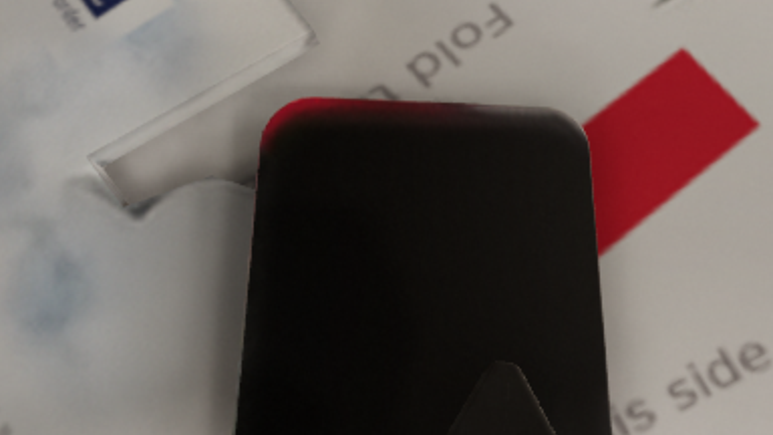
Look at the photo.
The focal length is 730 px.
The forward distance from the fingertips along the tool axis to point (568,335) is 1.4 in.
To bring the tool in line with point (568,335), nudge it right.
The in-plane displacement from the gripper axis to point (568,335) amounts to 0.5 in to the right and 0.6 in down.
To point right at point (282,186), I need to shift 1.9 in to the left and 0.5 in up.
